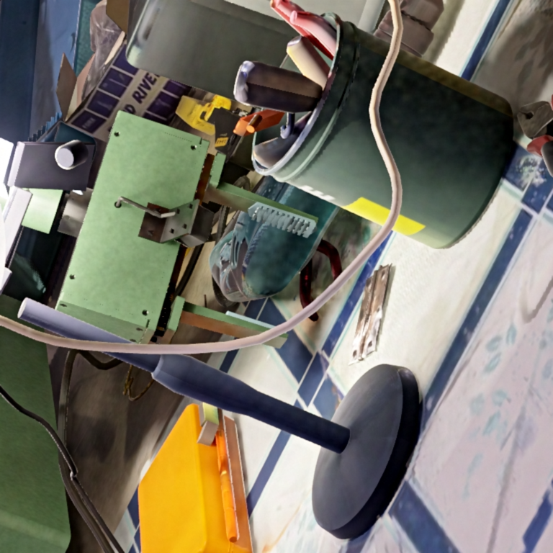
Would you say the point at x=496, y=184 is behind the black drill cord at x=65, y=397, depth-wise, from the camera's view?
no
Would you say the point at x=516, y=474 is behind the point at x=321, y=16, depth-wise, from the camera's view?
no
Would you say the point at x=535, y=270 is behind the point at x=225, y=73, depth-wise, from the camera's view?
no
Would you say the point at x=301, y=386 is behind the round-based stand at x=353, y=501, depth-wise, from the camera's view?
yes
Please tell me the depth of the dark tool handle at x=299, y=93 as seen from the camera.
Maybe 1.23 m.
